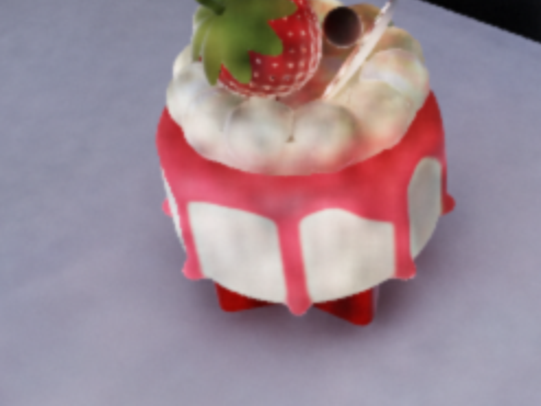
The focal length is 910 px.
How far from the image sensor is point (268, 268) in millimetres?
194

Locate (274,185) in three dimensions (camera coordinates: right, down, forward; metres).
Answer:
(0.001, -0.004, 0.183)

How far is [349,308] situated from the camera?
0.691 ft

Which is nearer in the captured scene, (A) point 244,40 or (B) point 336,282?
(A) point 244,40

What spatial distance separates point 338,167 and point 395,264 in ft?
0.103

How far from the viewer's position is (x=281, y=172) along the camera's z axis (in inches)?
7.16

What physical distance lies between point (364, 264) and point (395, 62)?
1.71 inches

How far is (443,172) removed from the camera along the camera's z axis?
8.14 inches

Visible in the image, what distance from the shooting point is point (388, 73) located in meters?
0.185

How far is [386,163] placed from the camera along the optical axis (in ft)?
0.608

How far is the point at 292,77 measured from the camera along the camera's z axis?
0.588 ft

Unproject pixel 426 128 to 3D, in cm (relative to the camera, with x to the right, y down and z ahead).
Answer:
(3.3, -1.6, 19.3)

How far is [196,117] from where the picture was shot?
18.4cm

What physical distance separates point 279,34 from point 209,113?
0.073 feet

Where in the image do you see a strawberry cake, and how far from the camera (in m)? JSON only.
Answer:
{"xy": [331, 154], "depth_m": 0.177}
